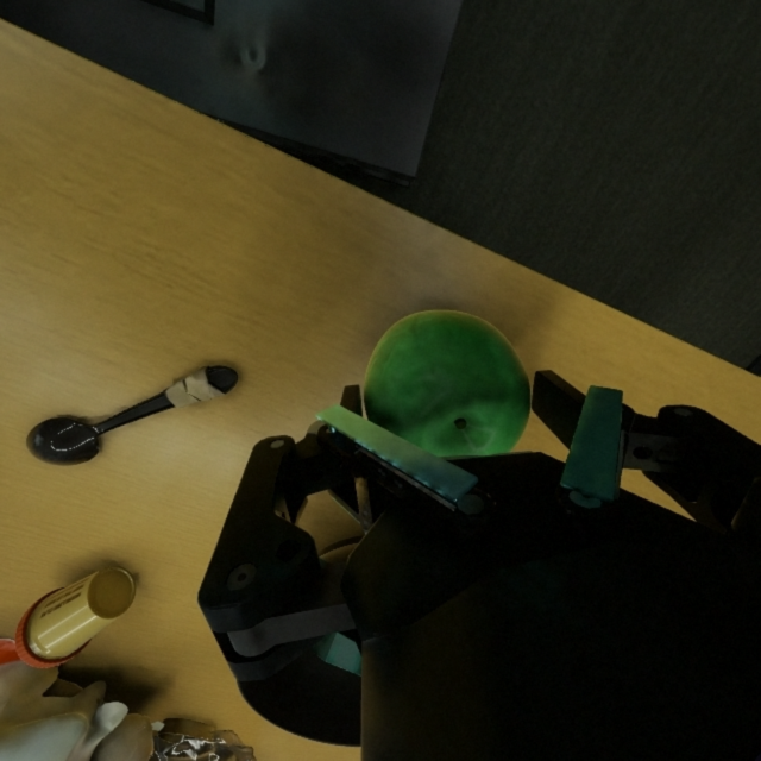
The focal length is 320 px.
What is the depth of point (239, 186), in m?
0.156
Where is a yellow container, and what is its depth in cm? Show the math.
Location: (64, 607)
Edges: (65, 587), (96, 633)
Span in the image = √((96 - 65)² + (633 - 587)²) = 55 px
Actual span ≈ 4.2 cm
Depth = focal length · actual span / span in the image = 320 · 4.2 / 55 = 24.4 cm
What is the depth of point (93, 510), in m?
0.236
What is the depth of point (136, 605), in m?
0.280
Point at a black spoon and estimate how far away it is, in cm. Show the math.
Location: (77, 448)
Edges: (29, 453), (236, 382)
Span in the image = √((236 - 29)² + (453 - 382)²) = 219 px
Actual span ≈ 14.1 cm
Depth = focal length · actual span / span in the image = 320 · 14.1 / 219 = 20.6 cm
